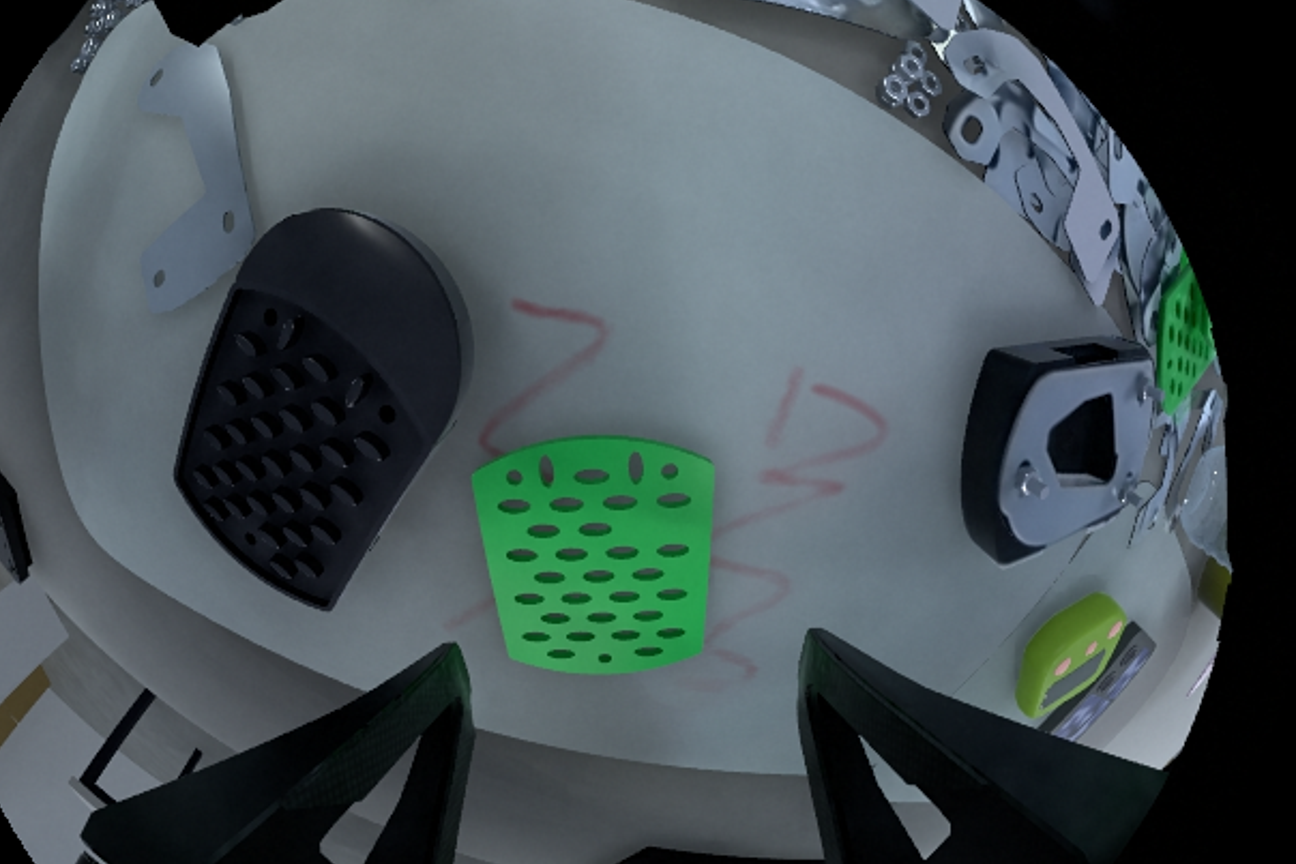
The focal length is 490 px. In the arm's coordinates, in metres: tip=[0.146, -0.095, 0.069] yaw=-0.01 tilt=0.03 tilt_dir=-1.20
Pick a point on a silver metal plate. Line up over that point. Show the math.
Silver metal plate: at (1084, 241)
Where the gripper would land: (625, 566)
Gap right in the image ≈ 0.143 m
Gap up in the image ≈ 0.098 m
Image right, in the arm's axes = (cos(yaw), sin(yaw)) = (cos(-0.01), sin(-0.01)) = (1.000, -0.010)
Image up, in the arm's axes = (-sin(yaw), cos(yaw)) = (0.010, 1.000)
Move = gap right × image right + gap up × image up = 0.143 × (1.000, -0.010) + 0.098 × (0.010, 1.000) = (0.144, 0.097) m
New position = tip + move = (0.146, -0.095) + (0.144, 0.097) = (0.290, 0.002) m
Length of the move = √(0.144² + 0.097²) = 0.174 m
Already lined up (within 0.02 m)? 0.174 ≥ 0.02, so no
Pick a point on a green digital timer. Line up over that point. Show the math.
Green digital timer: at (1097, 618)
Where the gripper would land: (625, 566)
Gap right in the image ≈ 0.211 m
Gap up in the image ≈ -0.050 m
Image right, in the arm's axes = (cos(yaw), sin(yaw)) = (cos(-0.01), sin(-0.01)) = (1.000, -0.010)
Image up, in the arm's axes = (-sin(yaw), cos(yaw)) = (0.010, 1.000)
Move = gap right × image right + gap up × image up = 0.211 × (1.000, -0.010) + (-0.050) × (0.010, 1.000) = (0.210, -0.052) m
New position = tip + move = (0.146, -0.095) + (0.210, -0.052) = (0.356, -0.147) m
Length of the move = √(0.210² + (-0.052)²) = 0.216 m
Already lined up (within 0.02 m)? 0.216 ≥ 0.02, so no
